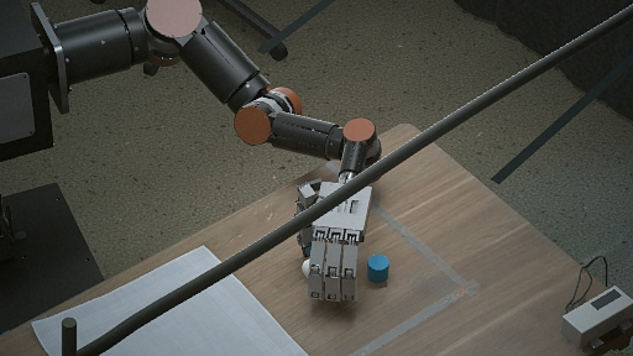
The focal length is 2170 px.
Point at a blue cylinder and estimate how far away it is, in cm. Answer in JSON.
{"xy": [380, 263], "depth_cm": 428.5}
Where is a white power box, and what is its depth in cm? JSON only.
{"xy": [576, 329], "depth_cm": 415.3}
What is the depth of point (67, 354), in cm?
299.2
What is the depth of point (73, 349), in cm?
298.8
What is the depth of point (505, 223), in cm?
442.6
